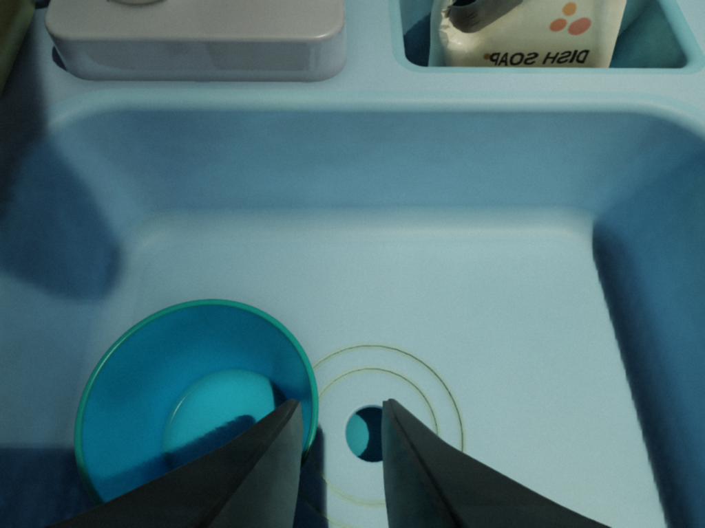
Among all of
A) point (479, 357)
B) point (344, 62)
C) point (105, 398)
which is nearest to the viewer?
point (105, 398)

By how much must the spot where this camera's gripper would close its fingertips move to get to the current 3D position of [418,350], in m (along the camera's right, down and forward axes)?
(0.026, -0.003, 0.063)

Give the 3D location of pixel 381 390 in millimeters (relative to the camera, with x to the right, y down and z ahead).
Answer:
(10, 44, 171)

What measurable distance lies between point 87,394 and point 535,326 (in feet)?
0.47

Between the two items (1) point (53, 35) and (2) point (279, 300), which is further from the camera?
(2) point (279, 300)

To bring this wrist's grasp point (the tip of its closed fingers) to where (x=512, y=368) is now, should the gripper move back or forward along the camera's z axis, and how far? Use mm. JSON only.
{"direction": "forward", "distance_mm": 61}

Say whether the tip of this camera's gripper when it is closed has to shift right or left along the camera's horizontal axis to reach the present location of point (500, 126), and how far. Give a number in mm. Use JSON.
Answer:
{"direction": "right", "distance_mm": 49}

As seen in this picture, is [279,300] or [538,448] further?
[279,300]

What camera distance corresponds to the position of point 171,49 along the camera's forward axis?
13.9 cm

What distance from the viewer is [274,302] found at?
0.596 feet

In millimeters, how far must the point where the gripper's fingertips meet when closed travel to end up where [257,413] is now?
58

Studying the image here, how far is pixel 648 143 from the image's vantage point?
160mm

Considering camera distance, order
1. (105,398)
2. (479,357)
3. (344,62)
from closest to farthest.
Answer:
(105,398) → (344,62) → (479,357)

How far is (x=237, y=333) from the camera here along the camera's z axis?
14.8 centimetres

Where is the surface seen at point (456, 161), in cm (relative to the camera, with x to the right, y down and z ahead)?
(3.5, -3.5, 16.9)

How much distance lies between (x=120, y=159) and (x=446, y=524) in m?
0.15

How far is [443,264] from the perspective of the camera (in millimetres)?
190

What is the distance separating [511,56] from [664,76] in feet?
0.15

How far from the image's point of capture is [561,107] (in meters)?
0.15

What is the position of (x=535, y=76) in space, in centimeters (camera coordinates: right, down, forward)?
(5.6, -5.8, 15.3)

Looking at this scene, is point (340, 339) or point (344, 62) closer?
point (344, 62)

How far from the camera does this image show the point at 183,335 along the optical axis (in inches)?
5.66

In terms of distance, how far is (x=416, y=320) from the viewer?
18.1 cm

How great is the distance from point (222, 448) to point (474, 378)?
119 mm

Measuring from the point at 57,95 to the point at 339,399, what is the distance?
0.13 meters

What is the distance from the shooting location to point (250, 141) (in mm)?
158

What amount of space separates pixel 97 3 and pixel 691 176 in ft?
0.60
